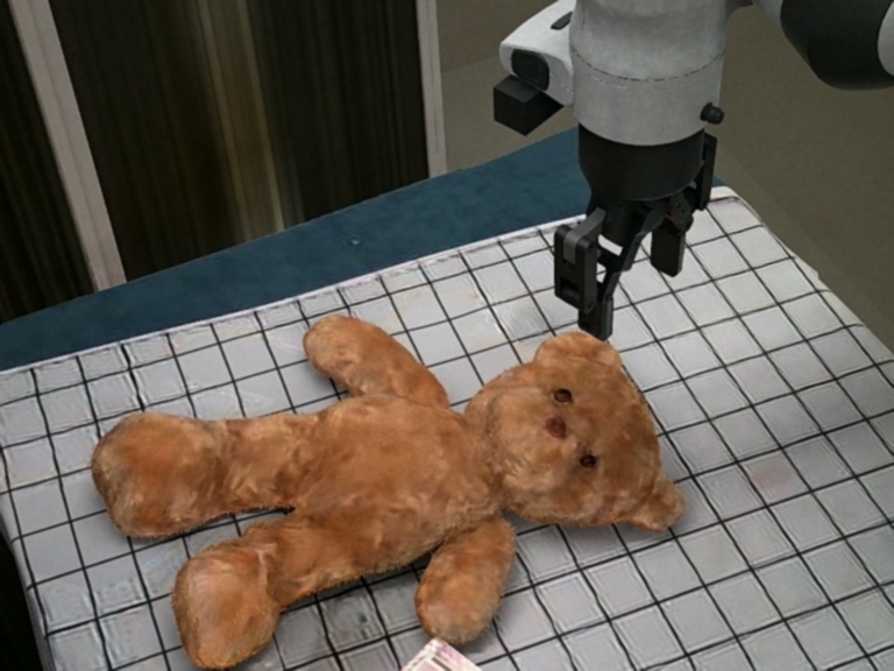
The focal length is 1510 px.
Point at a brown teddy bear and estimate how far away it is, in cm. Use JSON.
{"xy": [385, 484], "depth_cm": 107.6}
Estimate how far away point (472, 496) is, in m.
1.084
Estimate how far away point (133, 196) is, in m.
1.695
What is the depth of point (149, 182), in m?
1.700
